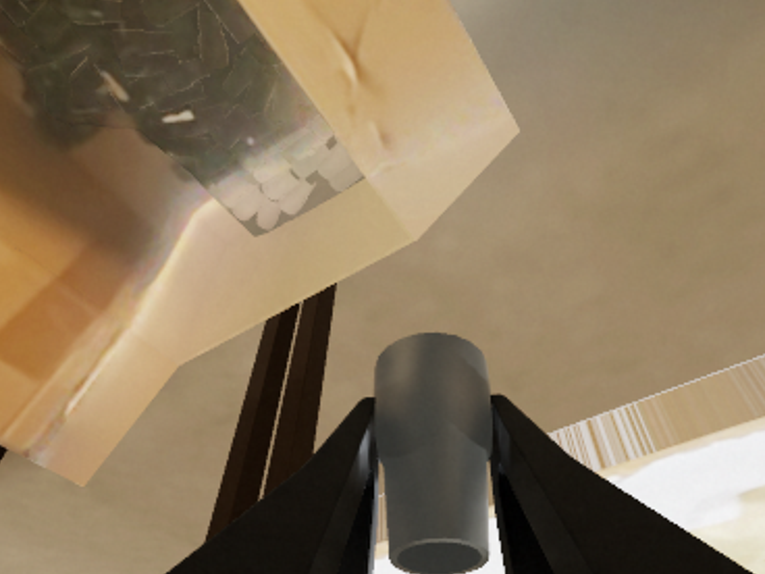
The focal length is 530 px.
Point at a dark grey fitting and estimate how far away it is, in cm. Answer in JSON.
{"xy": [425, 450], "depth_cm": 9.7}
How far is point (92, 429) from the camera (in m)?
0.451
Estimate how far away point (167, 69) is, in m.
0.474
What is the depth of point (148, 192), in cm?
58.2
